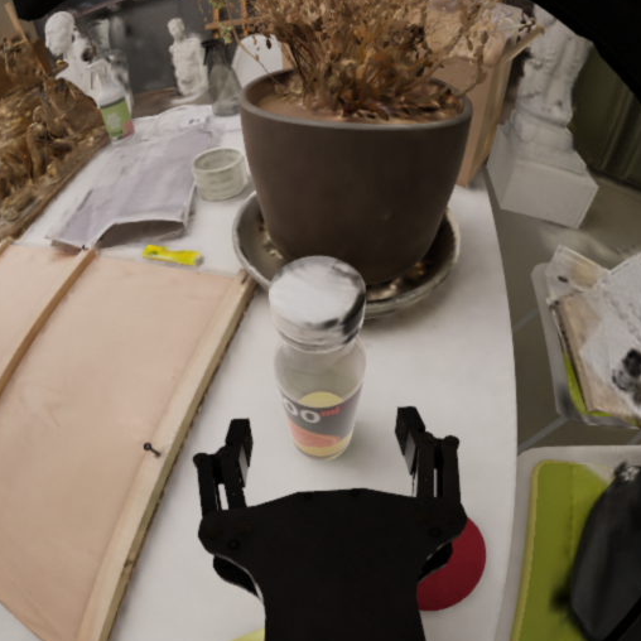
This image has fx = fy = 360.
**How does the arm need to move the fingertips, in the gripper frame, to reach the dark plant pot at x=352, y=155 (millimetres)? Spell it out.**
right: twenty-eight millimetres, up: one hundred twenty-nine millimetres and forward: one hundred thirty-three millimetres

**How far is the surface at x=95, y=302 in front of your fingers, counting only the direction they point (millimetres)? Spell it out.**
two hundred fifty-one millimetres

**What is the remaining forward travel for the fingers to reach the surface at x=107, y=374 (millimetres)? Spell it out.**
one hundred fifty-nine millimetres

